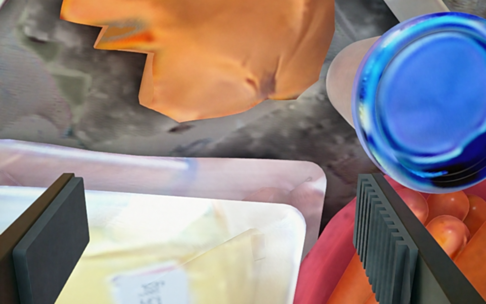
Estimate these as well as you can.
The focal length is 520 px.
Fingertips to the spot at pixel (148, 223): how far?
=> 11.9 cm
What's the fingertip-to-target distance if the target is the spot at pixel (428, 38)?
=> 11.1 cm
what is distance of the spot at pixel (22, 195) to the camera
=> 26.1 cm
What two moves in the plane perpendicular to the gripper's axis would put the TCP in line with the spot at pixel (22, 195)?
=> 10.4 cm left, then 3.6 cm down
